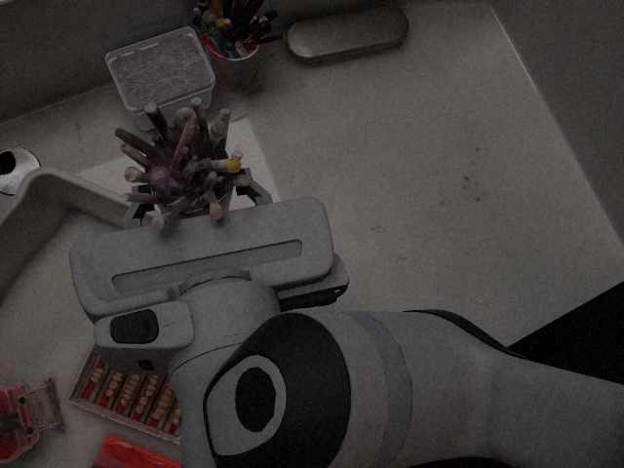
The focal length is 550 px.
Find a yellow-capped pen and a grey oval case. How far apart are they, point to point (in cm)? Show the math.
Yellow-capped pen: pixel (218, 166), depth ~ 43.0 cm
Grey oval case: pixel (384, 31), depth ~ 73.8 cm
Difference in the image plane ~ 27.9 cm
Depth difference = 73.8 - 43.0 = 30.8 cm
Distance = sqrt(difference in the image plane**2 + depth difference**2) = sqrt(27.9**2 + 30.8**2) = 41.6 cm
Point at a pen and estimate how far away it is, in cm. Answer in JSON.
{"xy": [123, 136], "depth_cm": 39.7}
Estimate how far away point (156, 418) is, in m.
0.62
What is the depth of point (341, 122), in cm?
72.9
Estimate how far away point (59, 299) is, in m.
0.63
